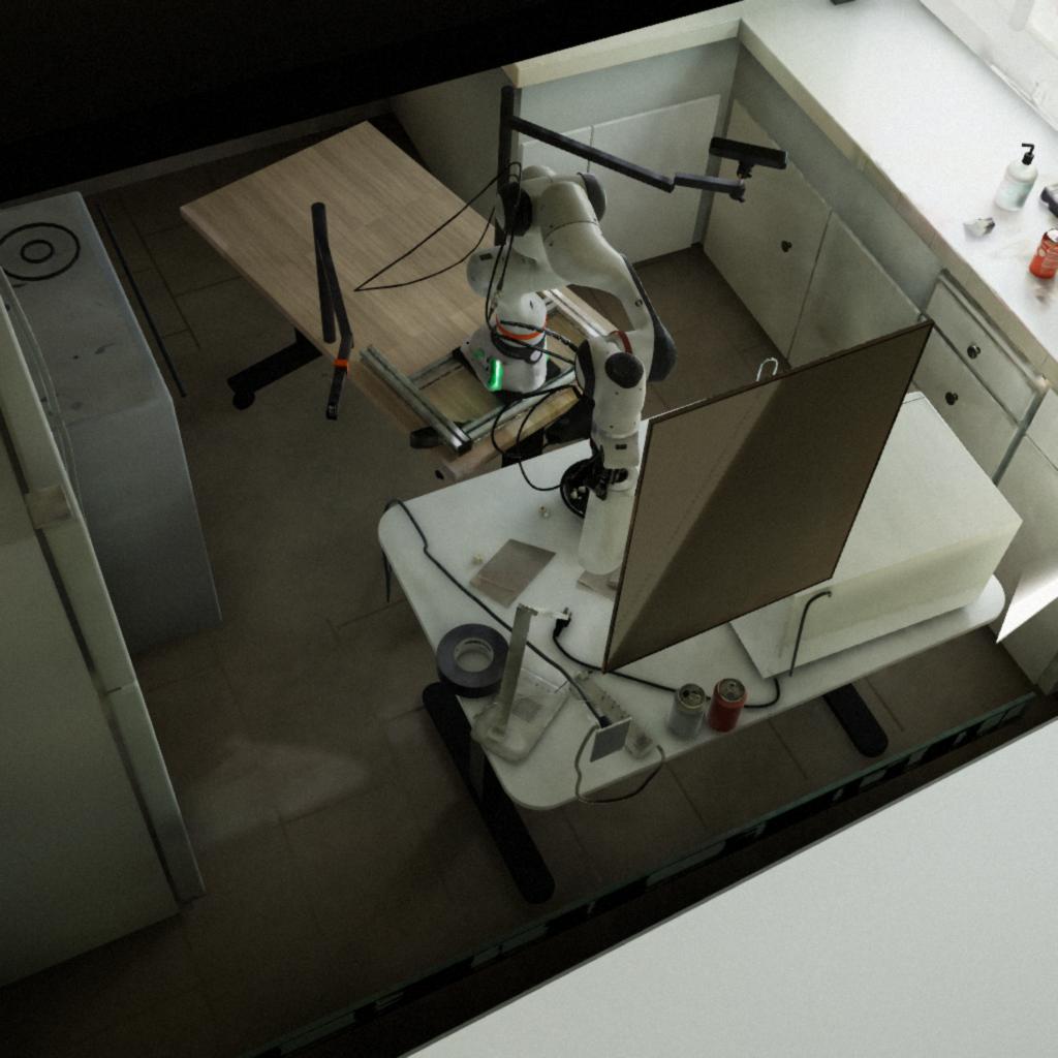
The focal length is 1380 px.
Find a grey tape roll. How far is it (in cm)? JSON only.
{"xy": [448, 647], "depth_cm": 281.4}
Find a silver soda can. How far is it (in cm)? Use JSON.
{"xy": [684, 714], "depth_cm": 269.3}
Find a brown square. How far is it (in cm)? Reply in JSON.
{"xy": [518, 568], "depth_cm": 299.5}
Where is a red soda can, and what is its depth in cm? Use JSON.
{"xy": [724, 719], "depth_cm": 273.6}
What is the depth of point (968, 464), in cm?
283.3
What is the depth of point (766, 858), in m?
3.432
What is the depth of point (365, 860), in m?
3.371
